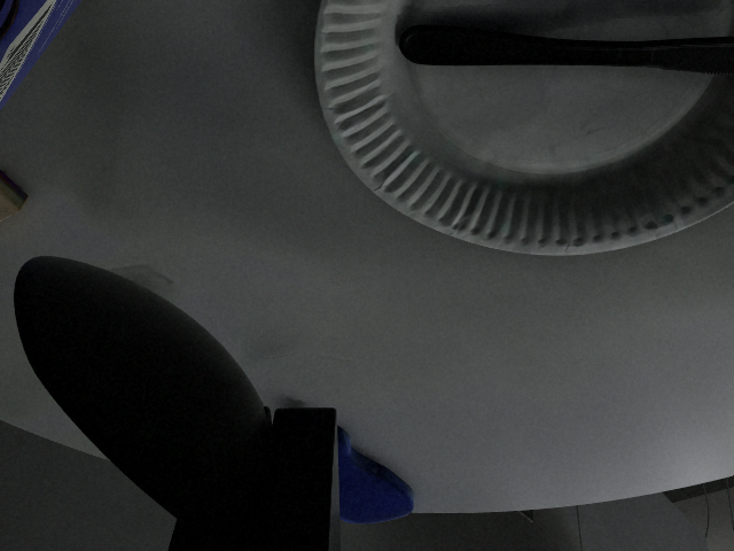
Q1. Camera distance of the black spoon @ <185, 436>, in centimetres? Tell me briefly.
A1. Around 6.6 cm.

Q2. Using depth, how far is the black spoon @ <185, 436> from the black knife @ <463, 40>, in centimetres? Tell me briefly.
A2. ~32.0 cm

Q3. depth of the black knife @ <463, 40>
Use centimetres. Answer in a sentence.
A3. It's about 35.8 cm away.

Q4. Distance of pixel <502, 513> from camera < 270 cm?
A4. Yes.

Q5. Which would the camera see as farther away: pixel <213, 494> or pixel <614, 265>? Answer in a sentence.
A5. It would be pixel <614, 265>.

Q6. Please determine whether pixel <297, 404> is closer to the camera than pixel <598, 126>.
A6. No.

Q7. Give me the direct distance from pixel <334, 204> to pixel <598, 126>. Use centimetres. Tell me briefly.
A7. Just about 14.3 cm.

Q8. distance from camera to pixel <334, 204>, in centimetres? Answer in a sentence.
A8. Pixel <334, 204> sits about 44.2 cm away.

